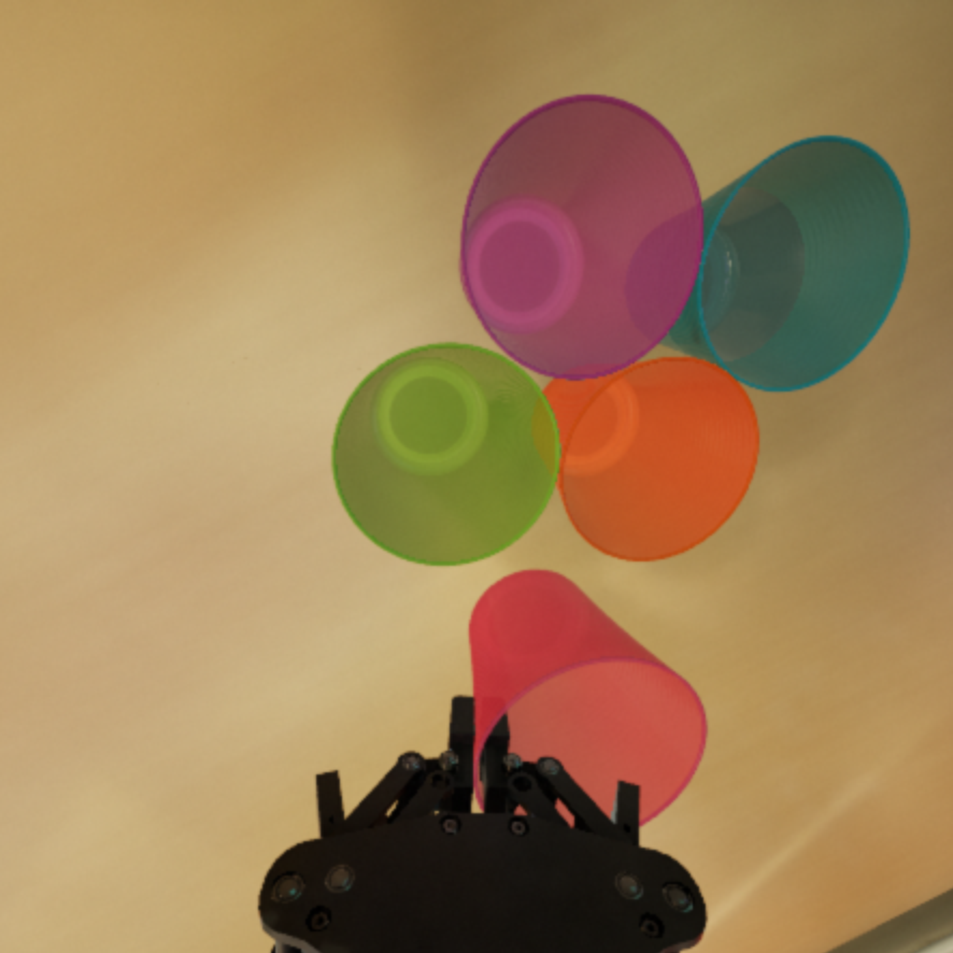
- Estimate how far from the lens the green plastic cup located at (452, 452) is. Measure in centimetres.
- 25.2 cm.
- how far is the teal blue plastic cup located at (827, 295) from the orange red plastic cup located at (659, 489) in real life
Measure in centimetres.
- 9.5 cm.
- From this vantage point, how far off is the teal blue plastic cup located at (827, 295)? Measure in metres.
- 0.200 m.
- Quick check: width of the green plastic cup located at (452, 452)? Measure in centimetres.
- 7.7 cm.
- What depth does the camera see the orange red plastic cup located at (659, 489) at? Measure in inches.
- 9.1 in.
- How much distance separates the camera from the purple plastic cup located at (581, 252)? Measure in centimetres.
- 22.5 cm.
